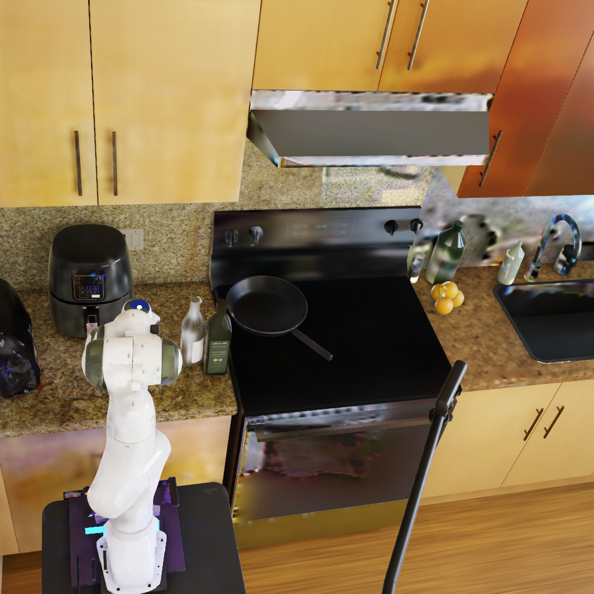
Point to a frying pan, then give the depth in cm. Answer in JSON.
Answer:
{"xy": [275, 314], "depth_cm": 268.6}

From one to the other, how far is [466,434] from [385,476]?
1.186 feet

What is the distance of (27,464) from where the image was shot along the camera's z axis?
7.946 ft

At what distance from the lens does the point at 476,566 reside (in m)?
3.12

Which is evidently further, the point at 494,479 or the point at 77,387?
the point at 494,479

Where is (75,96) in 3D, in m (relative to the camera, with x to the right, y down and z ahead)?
(-0.554, -0.502, 1.895)

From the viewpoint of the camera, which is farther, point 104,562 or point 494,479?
point 494,479

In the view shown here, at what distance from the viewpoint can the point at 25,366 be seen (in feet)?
7.48

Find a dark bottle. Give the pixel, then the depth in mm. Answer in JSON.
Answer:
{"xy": [218, 322], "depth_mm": 2352}

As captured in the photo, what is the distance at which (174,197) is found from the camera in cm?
218.1

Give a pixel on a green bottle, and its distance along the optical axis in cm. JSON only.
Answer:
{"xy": [449, 259], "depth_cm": 289.9}

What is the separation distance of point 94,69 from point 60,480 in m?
1.38

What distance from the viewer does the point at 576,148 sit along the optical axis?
2405mm

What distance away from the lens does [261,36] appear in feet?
6.22

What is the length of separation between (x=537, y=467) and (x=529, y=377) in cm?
72.6

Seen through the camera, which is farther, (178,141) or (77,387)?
(77,387)

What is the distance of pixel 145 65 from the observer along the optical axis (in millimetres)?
1881

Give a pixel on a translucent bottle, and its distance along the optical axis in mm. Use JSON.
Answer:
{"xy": [195, 330], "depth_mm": 2403}

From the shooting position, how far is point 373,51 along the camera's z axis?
2.00 m

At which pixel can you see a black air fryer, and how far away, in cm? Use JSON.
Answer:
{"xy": [83, 252], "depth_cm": 237.6}

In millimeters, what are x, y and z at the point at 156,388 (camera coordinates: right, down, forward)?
(-452, 293, 2436)

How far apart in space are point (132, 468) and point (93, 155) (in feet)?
2.74
